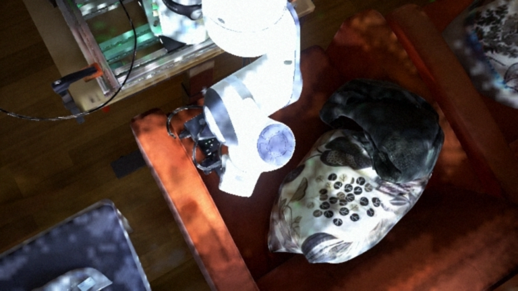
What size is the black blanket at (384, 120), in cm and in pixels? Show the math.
True size ~ 29.1 cm
Edge pixels: (346, 82), (432, 168)
Size in pixels = sqrt((432 - 346)**2 + (168 - 82)**2) = 122 px
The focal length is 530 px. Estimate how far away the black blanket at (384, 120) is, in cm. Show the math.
Distance = focal length * true size / size in pixels = 530 * 29.1 / 122 = 126.4 cm
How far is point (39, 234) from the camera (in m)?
1.368
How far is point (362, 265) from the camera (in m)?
1.137
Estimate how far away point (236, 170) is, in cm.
97.6
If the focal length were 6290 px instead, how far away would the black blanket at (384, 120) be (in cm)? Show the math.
Distance = focal length * true size / size in pixels = 6290 * 29.1 / 122 = 1500.3 cm
